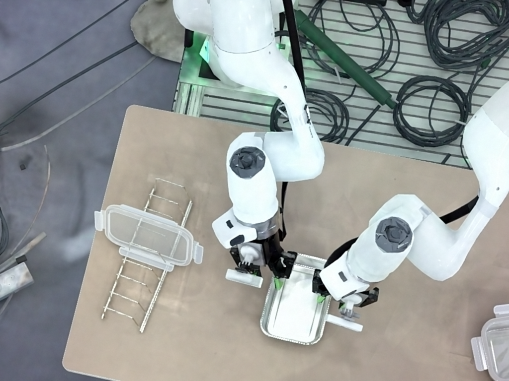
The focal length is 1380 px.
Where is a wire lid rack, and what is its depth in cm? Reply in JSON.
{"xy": [146, 313], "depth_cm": 284.6}
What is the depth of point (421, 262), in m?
2.568
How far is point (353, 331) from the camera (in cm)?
284.7
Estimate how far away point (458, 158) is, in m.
3.101
